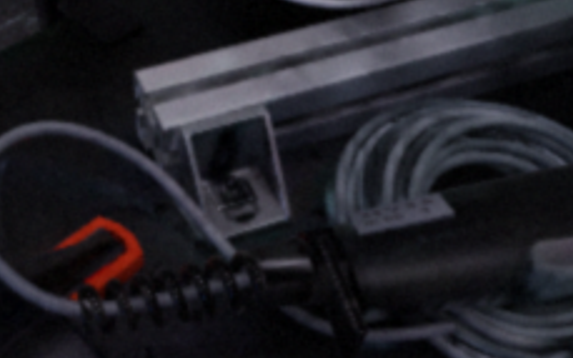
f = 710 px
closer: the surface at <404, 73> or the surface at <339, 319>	the surface at <339, 319>
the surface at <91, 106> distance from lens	36.0 cm
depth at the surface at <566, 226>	27.0 cm
